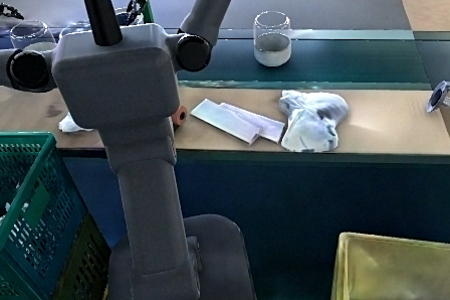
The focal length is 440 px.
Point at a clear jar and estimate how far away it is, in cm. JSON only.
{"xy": [276, 47], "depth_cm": 187.9}
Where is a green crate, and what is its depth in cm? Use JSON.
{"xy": [38, 281], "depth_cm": 145.4}
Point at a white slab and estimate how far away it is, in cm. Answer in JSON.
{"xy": [228, 123], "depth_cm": 165.9}
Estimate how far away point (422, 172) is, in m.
2.476
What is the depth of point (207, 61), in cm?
122.0
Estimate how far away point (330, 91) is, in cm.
181.9
